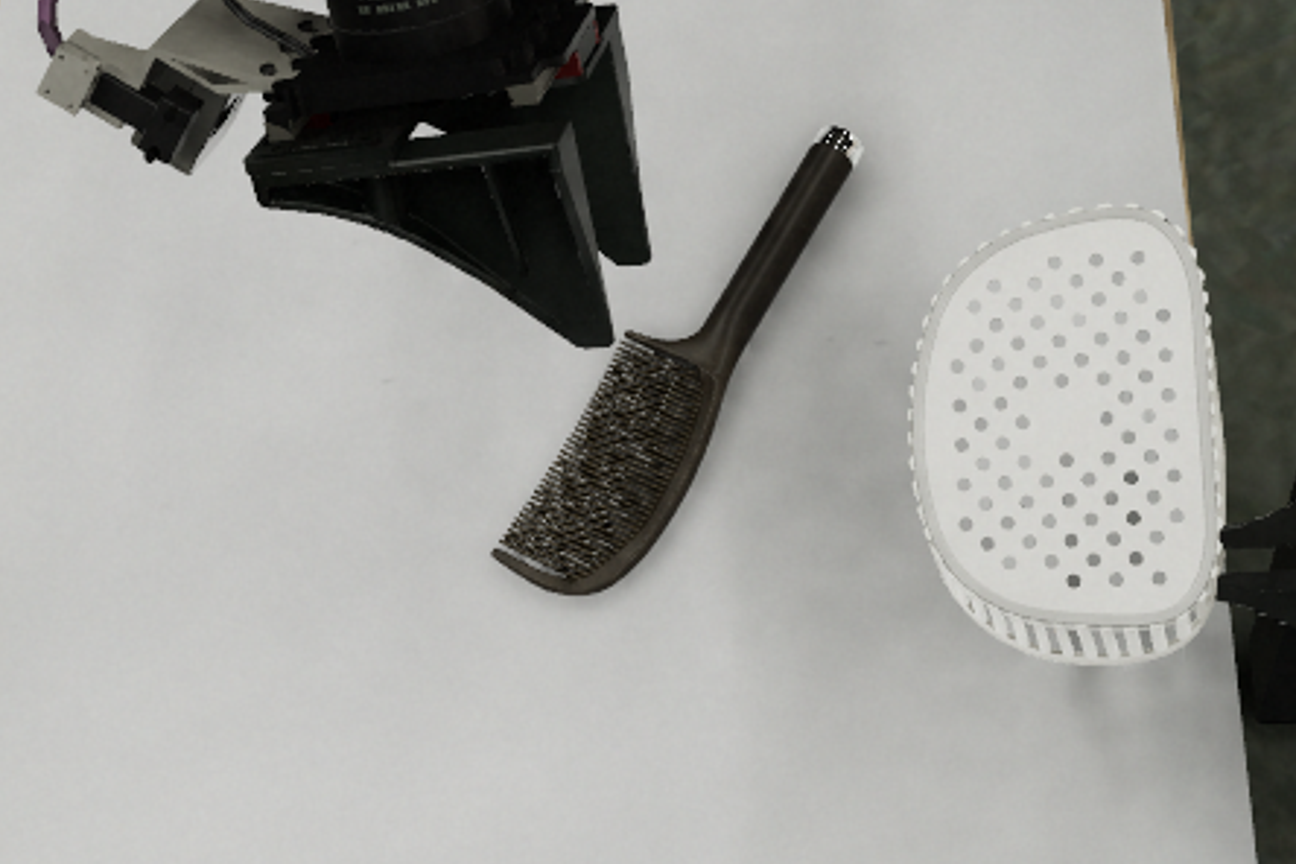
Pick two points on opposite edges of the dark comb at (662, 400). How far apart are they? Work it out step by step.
Physical span ≈ 21.6 cm
Opposite edges: (547, 592), (830, 125)
Apparent span = sqrt((830 - 547)^2 + (592 - 125)^2) = 546 px
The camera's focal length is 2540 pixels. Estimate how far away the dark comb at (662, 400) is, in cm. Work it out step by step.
Distance from the camera = focal length * physical span / apparent span = 2540 * 21.6 / 546 = 100.5 cm
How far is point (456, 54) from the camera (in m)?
0.782
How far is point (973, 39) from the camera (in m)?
1.025
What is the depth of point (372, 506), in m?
0.960
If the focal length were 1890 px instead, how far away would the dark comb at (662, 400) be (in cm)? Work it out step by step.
Distance from the camera = focal length * physical span / apparent span = 1890 * 21.6 / 546 = 74.8 cm
